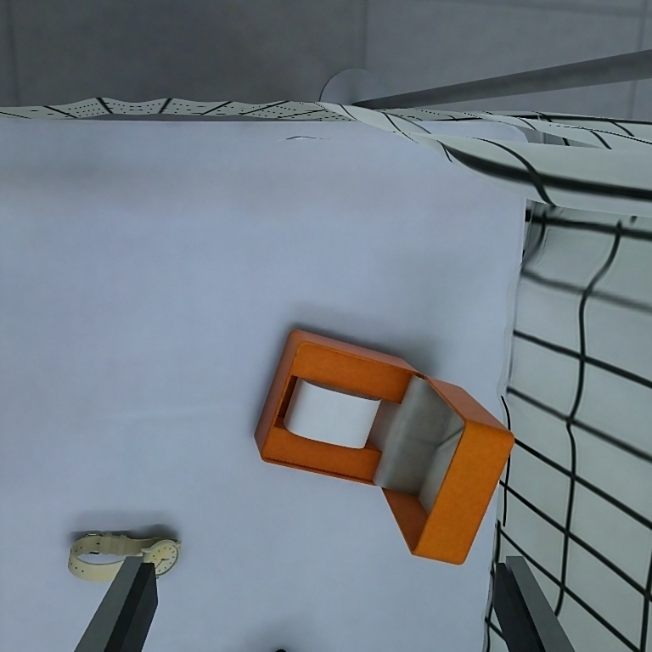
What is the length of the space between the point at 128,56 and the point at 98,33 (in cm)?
5.6

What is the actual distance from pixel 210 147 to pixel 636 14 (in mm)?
1238

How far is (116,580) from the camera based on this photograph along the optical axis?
0.15m

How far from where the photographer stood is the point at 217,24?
44.82 inches

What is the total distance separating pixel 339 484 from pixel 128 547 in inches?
7.24

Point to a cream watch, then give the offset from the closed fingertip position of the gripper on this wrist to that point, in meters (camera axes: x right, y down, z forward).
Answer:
(168,556), offset (-0.127, 0.124, 0.371)

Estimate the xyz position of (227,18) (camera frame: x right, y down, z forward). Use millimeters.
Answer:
(-170, -534, 1140)

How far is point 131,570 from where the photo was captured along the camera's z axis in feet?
0.51

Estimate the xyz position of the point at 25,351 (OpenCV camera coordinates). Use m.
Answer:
(-0.222, 0.018, 0.484)

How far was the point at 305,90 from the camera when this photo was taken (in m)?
1.21

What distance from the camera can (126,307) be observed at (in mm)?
495

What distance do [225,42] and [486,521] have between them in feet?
3.01

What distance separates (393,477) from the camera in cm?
53.9

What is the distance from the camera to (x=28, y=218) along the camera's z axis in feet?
1.49

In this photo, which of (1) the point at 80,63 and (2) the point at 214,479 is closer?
(2) the point at 214,479

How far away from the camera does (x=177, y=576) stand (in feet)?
1.86

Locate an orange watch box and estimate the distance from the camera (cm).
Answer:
(446, 475), 43.4 cm

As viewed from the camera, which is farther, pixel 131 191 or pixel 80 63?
pixel 80 63

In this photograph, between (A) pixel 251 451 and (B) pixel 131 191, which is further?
(A) pixel 251 451
